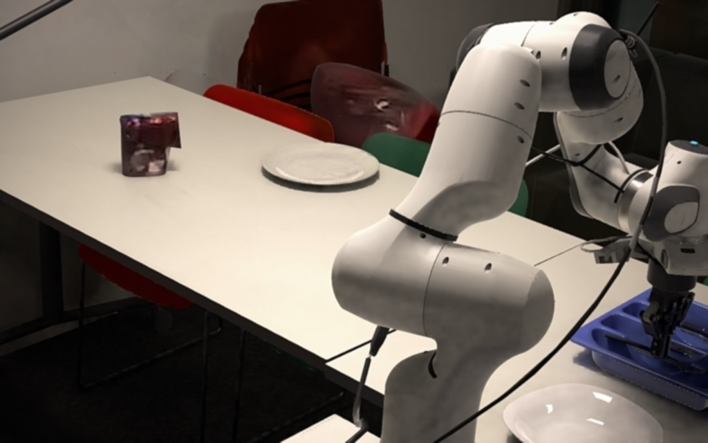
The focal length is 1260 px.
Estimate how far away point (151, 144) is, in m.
2.712
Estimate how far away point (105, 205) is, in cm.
257.4
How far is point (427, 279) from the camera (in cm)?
137.3
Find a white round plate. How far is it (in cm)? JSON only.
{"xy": [287, 164], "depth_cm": 282.7}
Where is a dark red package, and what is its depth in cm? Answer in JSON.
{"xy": [144, 144], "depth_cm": 270.6}
